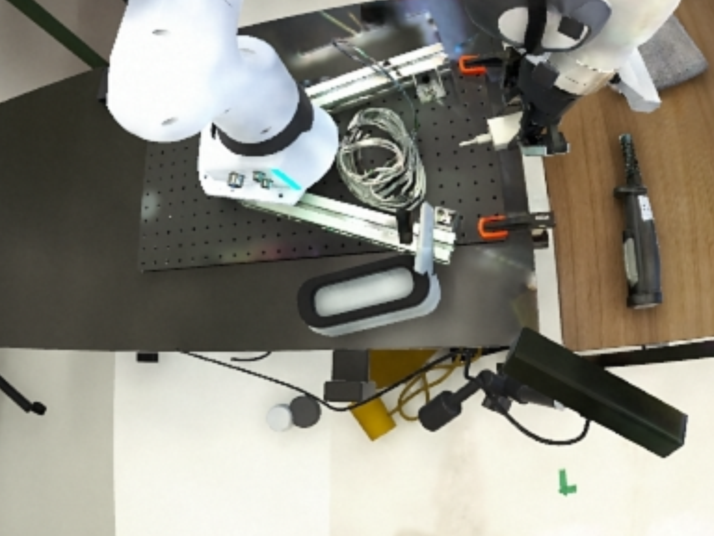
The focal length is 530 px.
point-to-point distance pixel (644, 47)–the coiled grey cable near (395, 123): 17.1 inches
point-to-point distance pixel (155, 442)–pixel (363, 378): 44.3 inches
point-to-point distance pixel (149, 401)–pixel (179, 414): 4.7 inches
point-to-point distance pixel (484, 67)–pixel (235, 332): 22.2 inches
